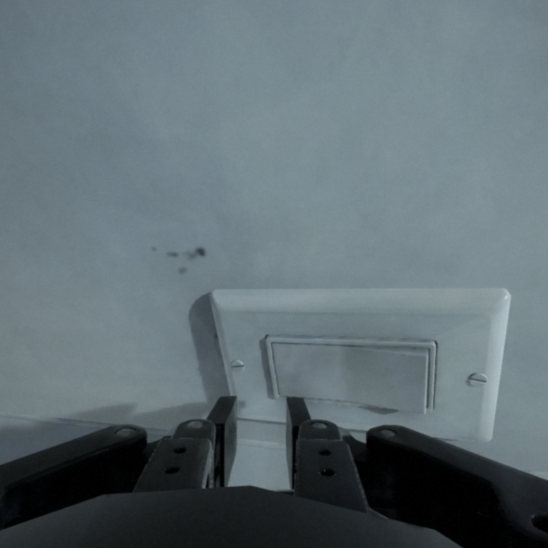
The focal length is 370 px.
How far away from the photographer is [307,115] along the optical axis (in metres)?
0.123

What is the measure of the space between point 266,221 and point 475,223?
7.3 cm

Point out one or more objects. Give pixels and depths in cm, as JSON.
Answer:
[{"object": "light switch", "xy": [365, 371], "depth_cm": 14.8}]

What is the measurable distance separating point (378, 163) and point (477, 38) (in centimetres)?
4.2

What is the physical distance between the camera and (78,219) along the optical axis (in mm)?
163

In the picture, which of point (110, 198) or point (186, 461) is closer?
point (186, 461)

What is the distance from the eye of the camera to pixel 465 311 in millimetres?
131

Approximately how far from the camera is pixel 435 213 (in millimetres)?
126

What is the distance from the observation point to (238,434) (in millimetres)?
197

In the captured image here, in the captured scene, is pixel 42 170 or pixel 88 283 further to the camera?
pixel 88 283

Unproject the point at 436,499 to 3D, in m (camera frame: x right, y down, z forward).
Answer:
(0.040, 0.055, 0.092)

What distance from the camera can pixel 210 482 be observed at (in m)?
0.086

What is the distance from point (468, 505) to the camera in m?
0.078

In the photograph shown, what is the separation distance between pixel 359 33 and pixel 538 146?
0.063 metres

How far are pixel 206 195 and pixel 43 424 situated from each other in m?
0.190

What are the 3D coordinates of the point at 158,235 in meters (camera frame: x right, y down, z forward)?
(-0.049, -0.016, 0.157)

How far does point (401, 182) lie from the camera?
0.125 metres

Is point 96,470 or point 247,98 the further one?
point 247,98
